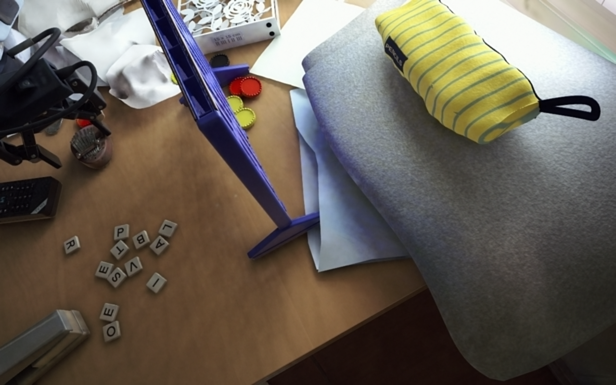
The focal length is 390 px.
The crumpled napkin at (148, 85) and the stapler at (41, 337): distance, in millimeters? 354
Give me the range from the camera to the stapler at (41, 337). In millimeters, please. 431
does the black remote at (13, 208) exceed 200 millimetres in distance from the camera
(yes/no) yes
